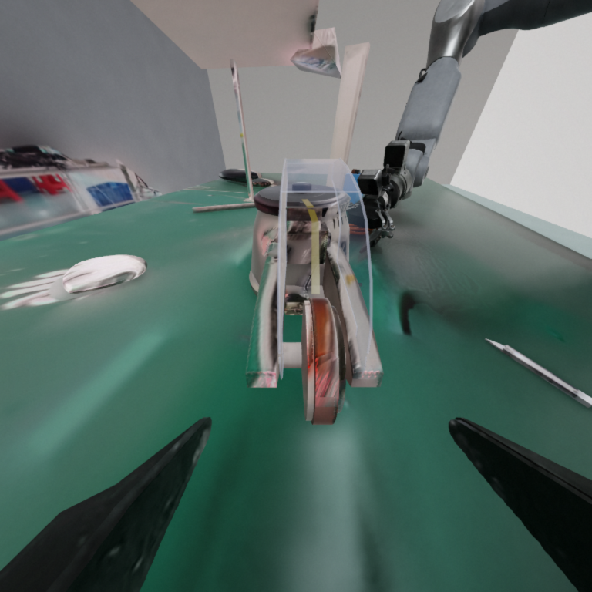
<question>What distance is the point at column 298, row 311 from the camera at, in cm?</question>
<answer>Roughly 21.1cm from the viewpoint.</answer>
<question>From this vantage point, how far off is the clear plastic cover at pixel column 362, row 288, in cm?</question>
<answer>It's 11.2cm away.</answer>
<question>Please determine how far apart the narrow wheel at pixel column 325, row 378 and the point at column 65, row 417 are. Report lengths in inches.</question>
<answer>About 9.4in apart.</answer>
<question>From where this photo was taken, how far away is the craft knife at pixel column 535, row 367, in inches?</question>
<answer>Its depth is about 7.9in.</answer>
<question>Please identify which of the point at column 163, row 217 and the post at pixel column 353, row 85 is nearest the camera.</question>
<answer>Pretty sure it's the post at pixel column 353, row 85.</answer>
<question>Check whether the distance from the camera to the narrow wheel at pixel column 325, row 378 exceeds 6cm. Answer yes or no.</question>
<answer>Yes</answer>
